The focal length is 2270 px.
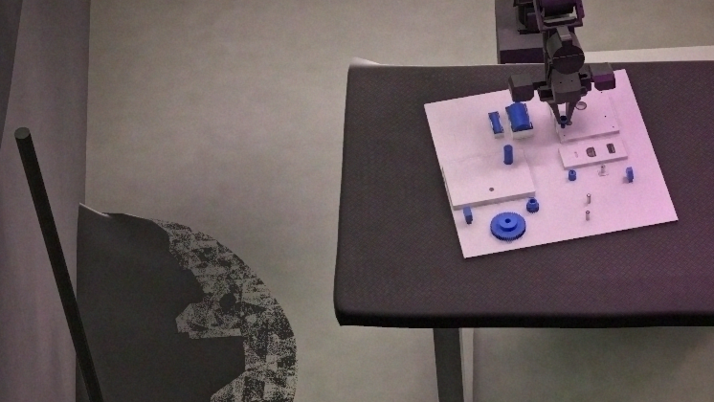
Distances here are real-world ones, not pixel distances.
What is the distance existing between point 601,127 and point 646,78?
16.5cm

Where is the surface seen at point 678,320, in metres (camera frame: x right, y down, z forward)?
(0.548, 0.203, 3.884)

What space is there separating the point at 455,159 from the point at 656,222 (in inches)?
15.35

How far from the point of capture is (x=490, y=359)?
4.771 meters

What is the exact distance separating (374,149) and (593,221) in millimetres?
438

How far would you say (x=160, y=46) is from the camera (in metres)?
5.471

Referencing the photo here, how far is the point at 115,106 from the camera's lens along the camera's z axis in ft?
17.546

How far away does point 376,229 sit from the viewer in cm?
404.8

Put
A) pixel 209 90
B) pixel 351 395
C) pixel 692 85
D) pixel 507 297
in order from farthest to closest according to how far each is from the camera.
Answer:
pixel 209 90 > pixel 351 395 > pixel 692 85 > pixel 507 297

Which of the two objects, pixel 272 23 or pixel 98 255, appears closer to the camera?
pixel 98 255

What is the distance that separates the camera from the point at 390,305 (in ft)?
12.892

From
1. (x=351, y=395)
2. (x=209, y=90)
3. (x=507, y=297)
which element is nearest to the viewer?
(x=507, y=297)

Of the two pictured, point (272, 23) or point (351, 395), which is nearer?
point (351, 395)

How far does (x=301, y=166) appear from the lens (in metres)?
5.177

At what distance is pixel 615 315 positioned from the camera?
12.744 feet

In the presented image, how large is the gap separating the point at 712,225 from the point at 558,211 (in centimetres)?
27.1

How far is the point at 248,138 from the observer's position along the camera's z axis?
5.247m

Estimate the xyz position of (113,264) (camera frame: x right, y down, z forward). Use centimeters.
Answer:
(-53.2, 13.9, 495.4)

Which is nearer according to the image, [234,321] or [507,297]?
[507,297]

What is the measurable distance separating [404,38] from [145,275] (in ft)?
3.050

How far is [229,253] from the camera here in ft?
16.471

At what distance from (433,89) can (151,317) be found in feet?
3.147

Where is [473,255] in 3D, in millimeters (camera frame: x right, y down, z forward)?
(204, 95, 3983)
